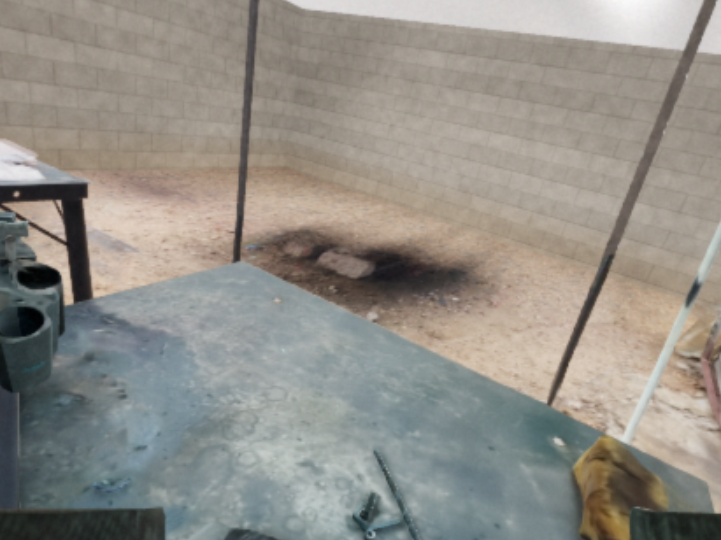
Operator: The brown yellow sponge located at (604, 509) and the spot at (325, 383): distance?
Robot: ~392 mm
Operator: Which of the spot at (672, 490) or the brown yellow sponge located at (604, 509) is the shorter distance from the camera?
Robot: The brown yellow sponge located at (604, 509)
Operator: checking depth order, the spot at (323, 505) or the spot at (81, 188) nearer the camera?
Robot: The spot at (323, 505)
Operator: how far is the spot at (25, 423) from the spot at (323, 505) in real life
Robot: ~356 mm
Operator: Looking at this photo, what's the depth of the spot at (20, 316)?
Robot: ~394 mm
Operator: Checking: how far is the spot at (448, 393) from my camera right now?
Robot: ~708 mm
